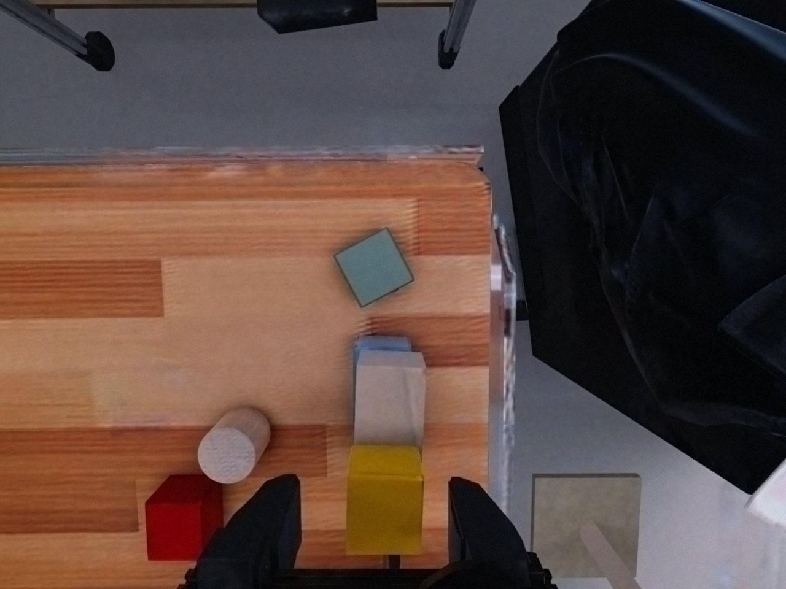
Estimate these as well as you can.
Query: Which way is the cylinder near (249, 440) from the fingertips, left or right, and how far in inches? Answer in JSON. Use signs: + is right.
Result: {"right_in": -2.5}
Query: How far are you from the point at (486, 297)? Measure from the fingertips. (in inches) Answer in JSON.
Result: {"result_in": 5.0}
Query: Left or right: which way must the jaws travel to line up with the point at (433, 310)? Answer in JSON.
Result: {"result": "right"}
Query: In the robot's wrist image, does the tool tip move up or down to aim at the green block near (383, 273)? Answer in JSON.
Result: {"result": "up"}
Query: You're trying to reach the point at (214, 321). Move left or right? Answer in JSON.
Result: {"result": "left"}
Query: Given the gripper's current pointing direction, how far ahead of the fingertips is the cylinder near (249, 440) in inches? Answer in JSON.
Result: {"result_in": 2.4}
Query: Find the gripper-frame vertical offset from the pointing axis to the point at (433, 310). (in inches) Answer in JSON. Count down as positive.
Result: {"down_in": -2.2}
